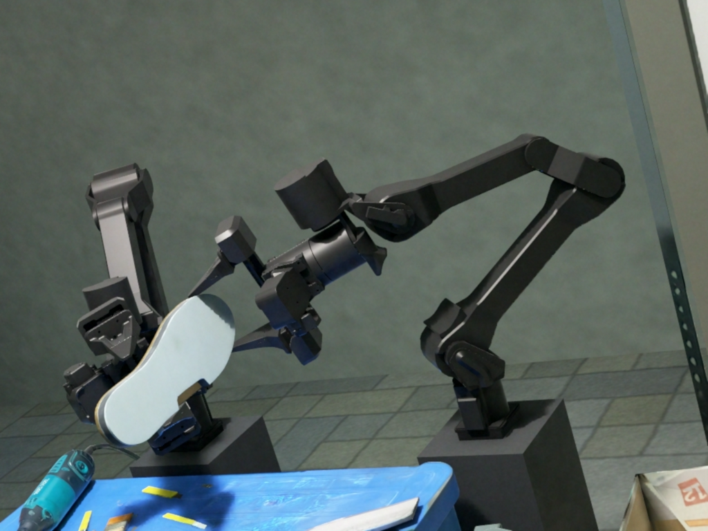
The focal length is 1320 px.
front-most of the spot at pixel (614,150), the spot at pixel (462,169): The spot at pixel (462,169)
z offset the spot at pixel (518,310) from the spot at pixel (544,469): 1.53 meters
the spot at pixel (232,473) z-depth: 1.80 meters
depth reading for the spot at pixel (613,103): 2.80 meters
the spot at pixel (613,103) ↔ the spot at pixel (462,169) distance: 1.37 meters
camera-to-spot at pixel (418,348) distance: 3.26 meters
